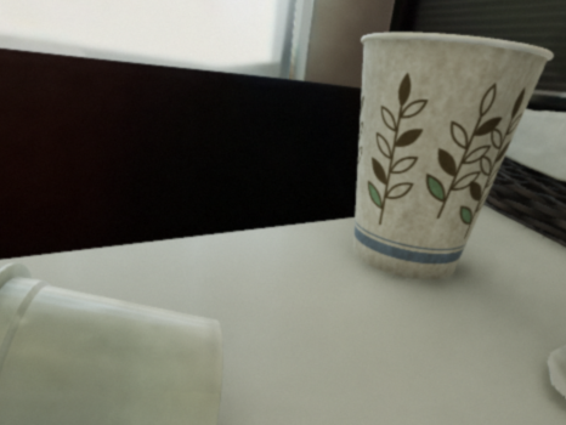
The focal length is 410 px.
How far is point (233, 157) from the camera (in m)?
0.79
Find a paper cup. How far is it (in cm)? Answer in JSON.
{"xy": [459, 86], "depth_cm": 17.1}
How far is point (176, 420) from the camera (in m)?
0.08
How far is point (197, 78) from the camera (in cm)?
72.9
